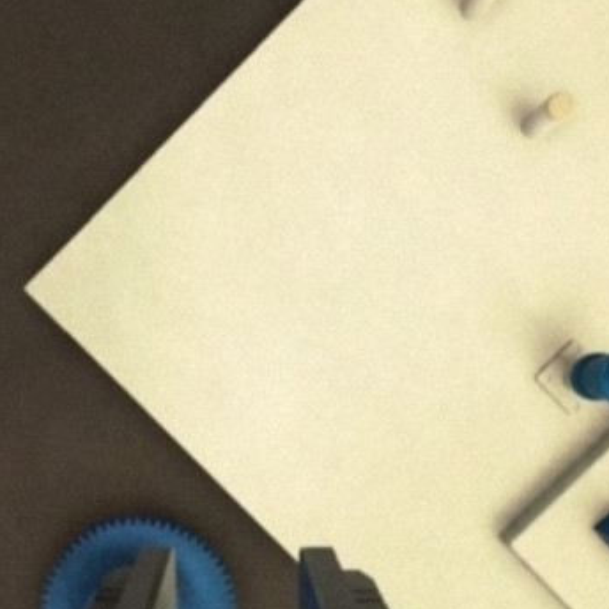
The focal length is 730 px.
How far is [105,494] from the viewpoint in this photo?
8.73 inches

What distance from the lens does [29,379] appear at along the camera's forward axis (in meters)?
0.222

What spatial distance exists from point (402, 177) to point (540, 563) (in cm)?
12.4

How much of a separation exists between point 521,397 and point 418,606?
0.073 metres

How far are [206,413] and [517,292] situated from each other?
10.2 cm

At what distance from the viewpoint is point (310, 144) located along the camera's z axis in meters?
0.234

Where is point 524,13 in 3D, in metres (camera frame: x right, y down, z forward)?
(0.063, -0.084, 0.246)

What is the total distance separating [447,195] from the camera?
23.8 cm

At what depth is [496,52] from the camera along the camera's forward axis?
24.4 centimetres

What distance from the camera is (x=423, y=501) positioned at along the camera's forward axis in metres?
0.229

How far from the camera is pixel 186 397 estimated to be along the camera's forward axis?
0.727 feet

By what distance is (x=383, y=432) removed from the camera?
0.751 ft

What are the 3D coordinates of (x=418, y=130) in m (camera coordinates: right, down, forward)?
(0.033, -0.051, 0.239)

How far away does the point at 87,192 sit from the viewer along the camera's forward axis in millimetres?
230

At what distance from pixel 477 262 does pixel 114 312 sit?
11.2 cm

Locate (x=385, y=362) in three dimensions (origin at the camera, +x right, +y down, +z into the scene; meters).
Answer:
(0.024, 0.019, 0.231)

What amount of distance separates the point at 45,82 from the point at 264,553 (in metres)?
0.164
